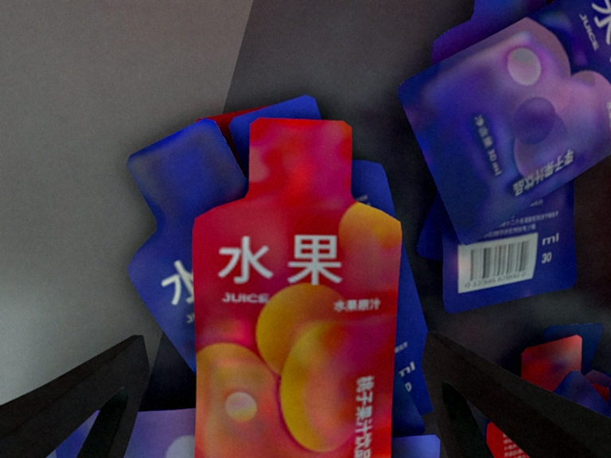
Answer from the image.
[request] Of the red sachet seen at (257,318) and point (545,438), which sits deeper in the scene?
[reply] The red sachet seen at (257,318), by depth.
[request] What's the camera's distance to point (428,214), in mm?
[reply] About 150 mm from the camera.
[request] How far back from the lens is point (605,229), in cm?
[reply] The depth is 17.8 cm.
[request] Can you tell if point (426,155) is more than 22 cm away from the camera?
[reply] nope
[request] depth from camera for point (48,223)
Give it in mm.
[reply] Somewhere near 122 mm.
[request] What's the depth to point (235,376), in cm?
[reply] The camera is 11.2 cm from point (235,376).
